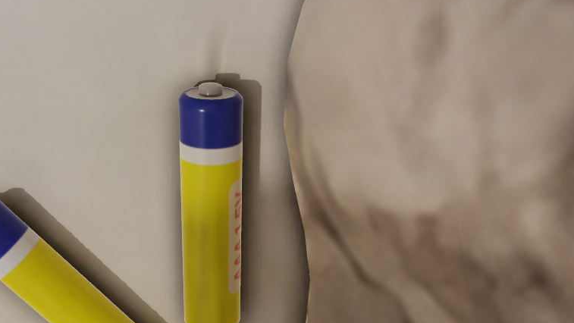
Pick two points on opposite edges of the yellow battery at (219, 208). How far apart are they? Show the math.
True size ≈ 1.0 cm
Endpoints: (181, 208), (241, 208)
Apparent size = 241 - 181 = 60 px
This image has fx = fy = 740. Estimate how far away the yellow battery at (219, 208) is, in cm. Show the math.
Distance = focal length * true size / apparent size = 740 * 1.0 / 60 = 12.3 cm
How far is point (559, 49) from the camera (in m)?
0.09
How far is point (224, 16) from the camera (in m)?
0.12
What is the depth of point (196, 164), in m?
0.12
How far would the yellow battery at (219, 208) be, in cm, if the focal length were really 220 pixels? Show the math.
Distance = focal length * true size / apparent size = 220 * 1.0 / 60 = 3.7 cm
